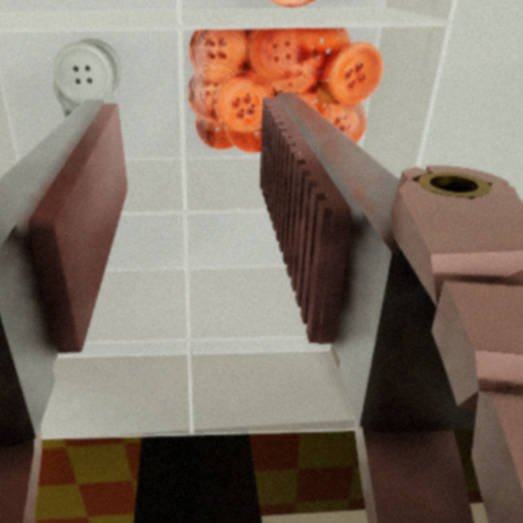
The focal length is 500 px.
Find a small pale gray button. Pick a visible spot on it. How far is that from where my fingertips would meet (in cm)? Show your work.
Where the fingertips would meet: pixel (192, 146), depth ≈ 10.7 cm
Small pale gray button: pixel (73, 63), depth ≈ 14.7 cm
Forward = object depth - fingertip depth = 14.7 - 10.7 = 4.0 cm
Right of the fingertips ≈ -3.6 cm
Down from the fingertips ≈ -3.4 cm
Straight-line distance = √(forward² + right² + down²) = √(4.0² + (-3.6)² + (-3.4)²) = 6.4 cm
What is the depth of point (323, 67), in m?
0.151
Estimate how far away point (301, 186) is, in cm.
6.7
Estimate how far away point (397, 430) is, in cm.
5.4
